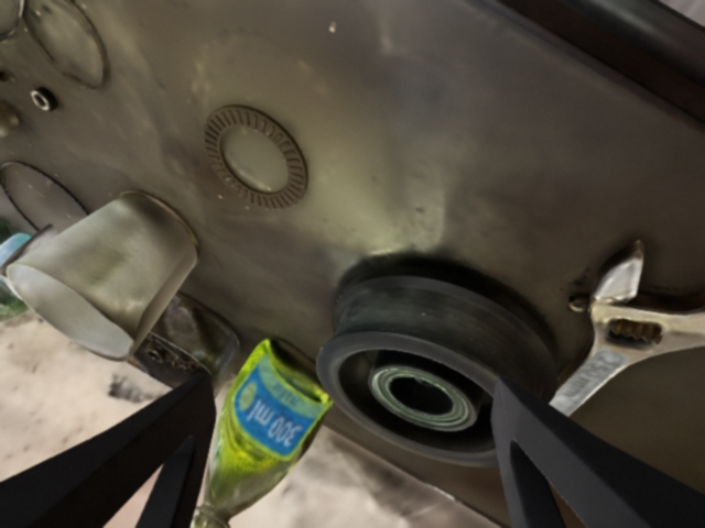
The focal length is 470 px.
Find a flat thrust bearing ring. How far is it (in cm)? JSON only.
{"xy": [249, 116], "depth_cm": 23.9}
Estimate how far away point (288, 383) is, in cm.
37.6
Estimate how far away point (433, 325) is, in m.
0.239
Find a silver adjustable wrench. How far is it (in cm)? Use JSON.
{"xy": [610, 345], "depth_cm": 23.7}
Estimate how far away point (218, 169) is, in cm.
27.7
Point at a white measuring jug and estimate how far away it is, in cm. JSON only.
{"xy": [123, 284], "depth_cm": 28.6}
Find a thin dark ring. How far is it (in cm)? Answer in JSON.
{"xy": [101, 54], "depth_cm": 25.1}
